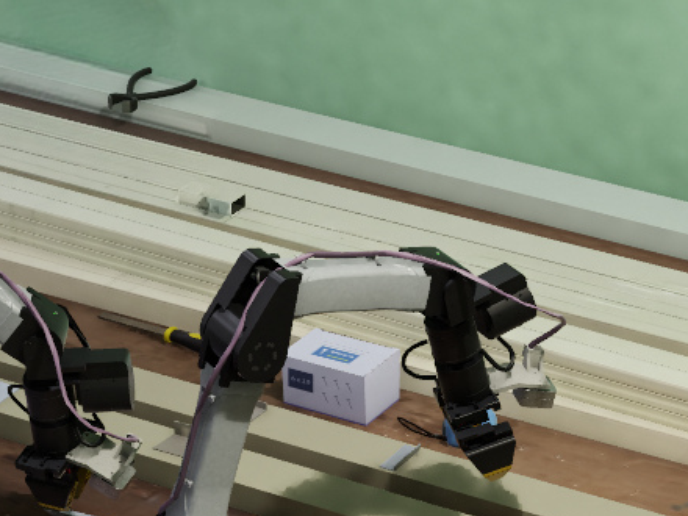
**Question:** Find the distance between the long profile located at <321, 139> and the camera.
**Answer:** about 4.71 m

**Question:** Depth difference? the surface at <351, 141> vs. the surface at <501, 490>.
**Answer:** about 0.96 m

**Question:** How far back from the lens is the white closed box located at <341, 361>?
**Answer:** about 3.98 m

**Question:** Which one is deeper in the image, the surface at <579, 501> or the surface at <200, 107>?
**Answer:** the surface at <200, 107>

